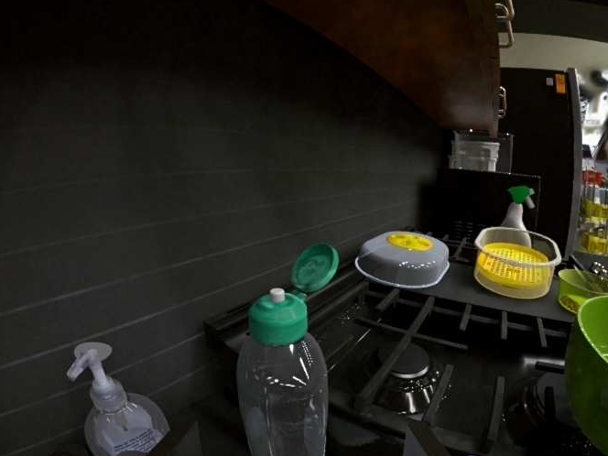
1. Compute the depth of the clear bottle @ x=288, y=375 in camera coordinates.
12.3 centimetres
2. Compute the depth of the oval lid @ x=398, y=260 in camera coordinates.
45.5 centimetres
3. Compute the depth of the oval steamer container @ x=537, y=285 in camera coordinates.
36.5 centimetres
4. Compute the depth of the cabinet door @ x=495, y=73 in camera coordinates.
42.7 centimetres
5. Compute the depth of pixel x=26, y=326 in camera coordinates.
15.7 centimetres
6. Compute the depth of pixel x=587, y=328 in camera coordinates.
16.7 centimetres
